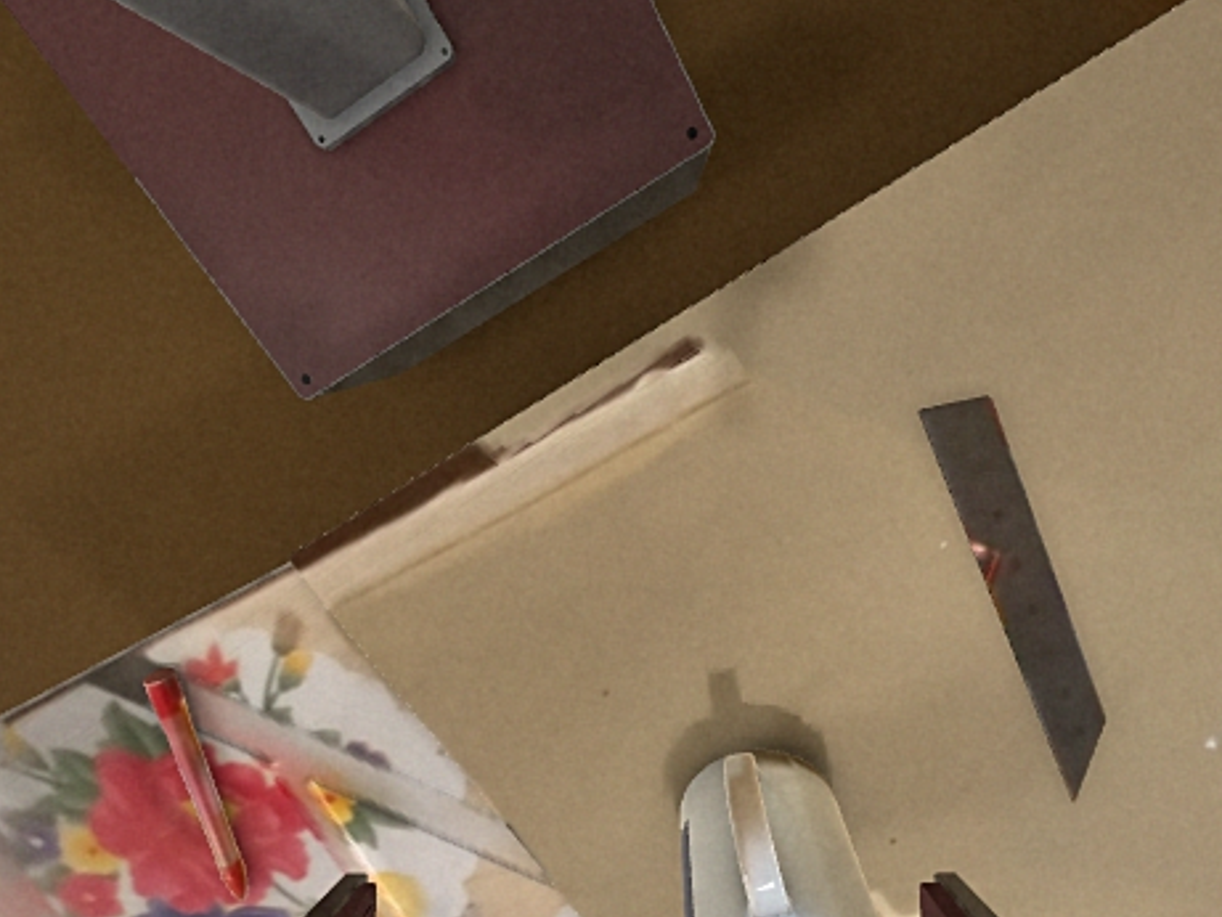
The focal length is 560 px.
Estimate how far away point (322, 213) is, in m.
0.63
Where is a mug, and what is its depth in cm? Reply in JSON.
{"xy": [785, 841], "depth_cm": 23.4}
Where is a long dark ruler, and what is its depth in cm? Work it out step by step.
Position in the image: (998, 531)
Endpoints: (994, 606), (1057, 582)
Span in pixels = sqrt((1057 - 994)**2 + (606 - 582)**2) = 67 px
Actual span ~ 3.0 cm
Distance = focal length * actual span / span in pixels = 560 * 3.0 / 67 = 25.1 cm
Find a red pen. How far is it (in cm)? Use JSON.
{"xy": [210, 807], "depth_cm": 29.4}
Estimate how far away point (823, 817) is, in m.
0.25
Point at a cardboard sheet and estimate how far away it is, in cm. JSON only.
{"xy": [1172, 345], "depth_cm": 22.9}
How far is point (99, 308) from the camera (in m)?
0.96
